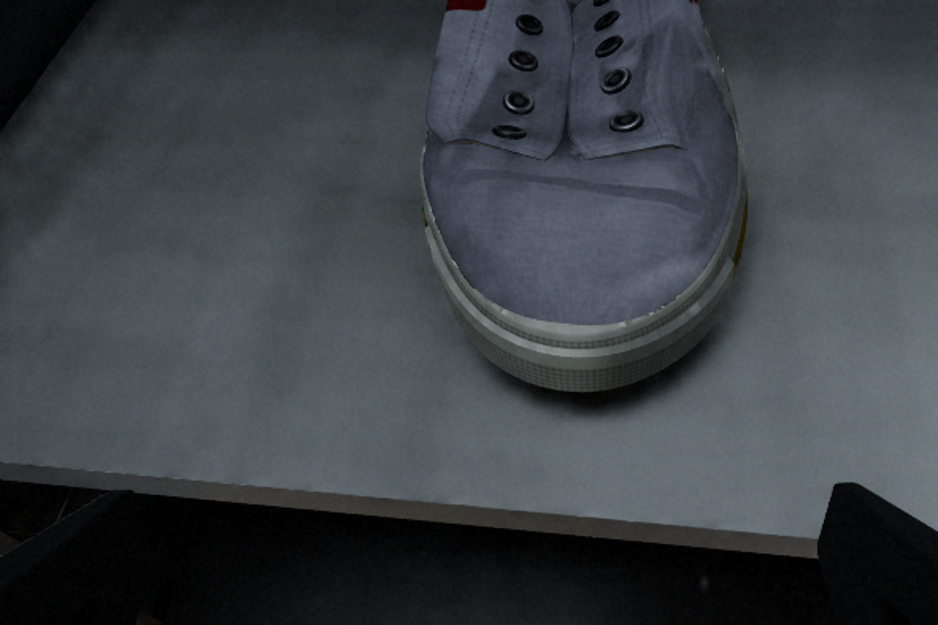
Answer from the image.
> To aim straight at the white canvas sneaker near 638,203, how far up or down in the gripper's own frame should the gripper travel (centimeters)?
1.1 centimetres up
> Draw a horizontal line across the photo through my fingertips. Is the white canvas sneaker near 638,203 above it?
yes
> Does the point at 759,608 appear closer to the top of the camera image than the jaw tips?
no
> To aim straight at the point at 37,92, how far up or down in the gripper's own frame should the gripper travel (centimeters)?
0.9 centimetres up
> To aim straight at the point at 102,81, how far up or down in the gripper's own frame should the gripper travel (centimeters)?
1.2 centimetres up
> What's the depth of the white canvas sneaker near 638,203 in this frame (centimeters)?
18.4 centimetres
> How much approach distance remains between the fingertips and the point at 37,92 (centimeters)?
21.2 centimetres
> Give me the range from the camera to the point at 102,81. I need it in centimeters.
29.0 centimetres
